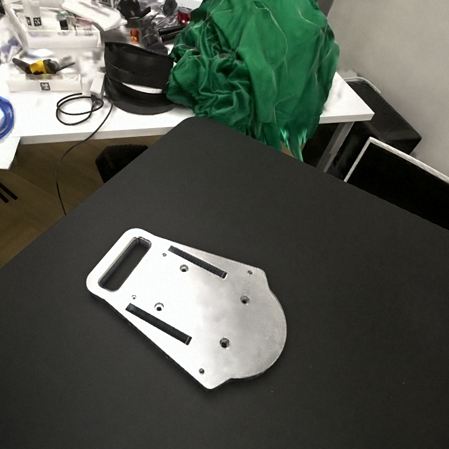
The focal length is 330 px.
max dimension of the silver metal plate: 283 mm
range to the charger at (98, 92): 774 mm
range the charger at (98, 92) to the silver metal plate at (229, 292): 580 mm
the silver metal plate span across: 171 mm
